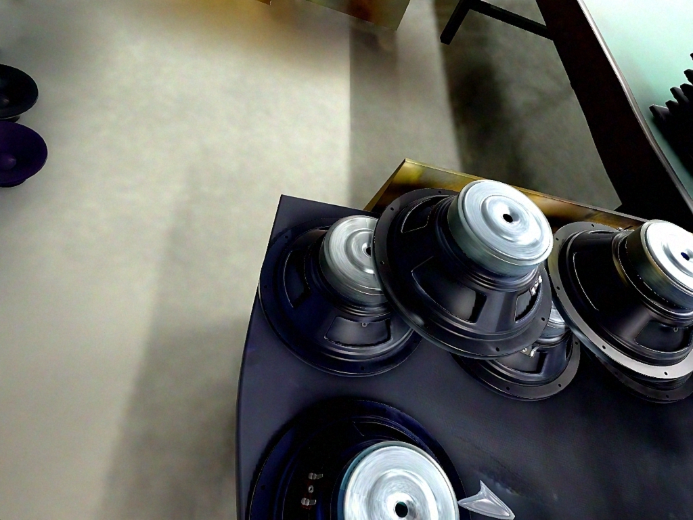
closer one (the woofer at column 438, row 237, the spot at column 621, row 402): The woofer at column 438, row 237
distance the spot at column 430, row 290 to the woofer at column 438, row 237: 0.051 m
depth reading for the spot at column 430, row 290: 0.426 m
